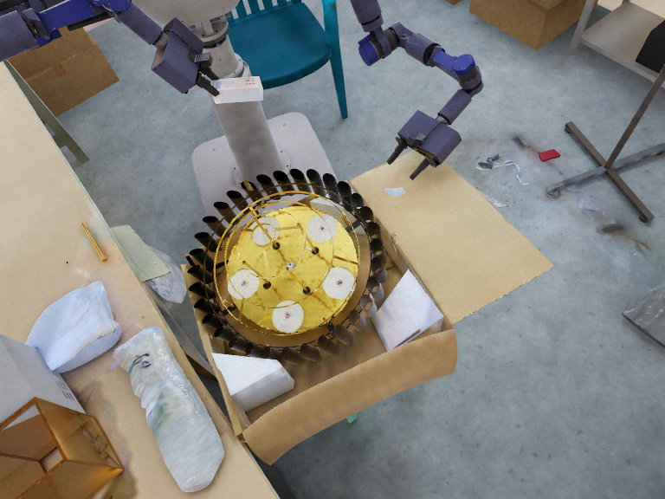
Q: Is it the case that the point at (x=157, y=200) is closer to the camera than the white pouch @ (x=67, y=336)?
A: no
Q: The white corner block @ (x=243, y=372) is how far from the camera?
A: 1.1 m
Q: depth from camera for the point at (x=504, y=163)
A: 2.3 m
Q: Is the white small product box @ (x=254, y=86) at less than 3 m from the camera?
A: yes
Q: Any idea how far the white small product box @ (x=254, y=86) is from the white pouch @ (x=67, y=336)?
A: 0.7 m
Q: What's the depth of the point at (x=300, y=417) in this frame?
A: 1.0 m
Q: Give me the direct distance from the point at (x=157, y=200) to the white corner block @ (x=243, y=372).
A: 1.6 m
